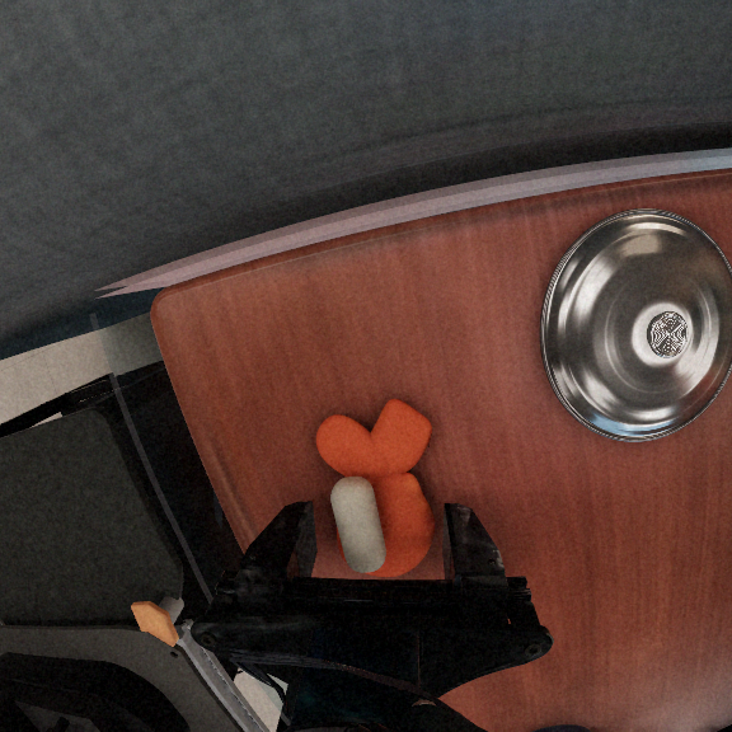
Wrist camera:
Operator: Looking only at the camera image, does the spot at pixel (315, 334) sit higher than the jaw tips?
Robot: Yes.
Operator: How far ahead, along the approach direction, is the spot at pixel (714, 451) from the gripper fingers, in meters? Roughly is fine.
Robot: Still 0.01 m.
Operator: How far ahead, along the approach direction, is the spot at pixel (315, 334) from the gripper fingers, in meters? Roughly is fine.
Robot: Still 0.01 m.
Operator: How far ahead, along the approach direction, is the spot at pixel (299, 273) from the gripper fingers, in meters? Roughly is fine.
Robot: Still 0.01 m.
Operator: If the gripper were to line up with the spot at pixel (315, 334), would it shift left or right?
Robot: Easy: left.
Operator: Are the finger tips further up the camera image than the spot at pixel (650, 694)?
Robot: Yes.
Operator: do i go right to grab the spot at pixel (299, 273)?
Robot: No
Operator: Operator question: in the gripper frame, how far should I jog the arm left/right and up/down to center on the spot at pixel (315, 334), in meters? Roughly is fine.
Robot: The gripper should go 0.02 m to the left and 0.07 m up.
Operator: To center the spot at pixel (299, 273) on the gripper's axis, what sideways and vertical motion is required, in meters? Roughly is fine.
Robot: The alignment correction needed for the spot at pixel (299, 273) in the end effector's frame is 0.03 m to the left and 0.10 m up.
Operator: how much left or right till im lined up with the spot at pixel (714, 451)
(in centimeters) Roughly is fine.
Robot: 15 cm to the right or so.
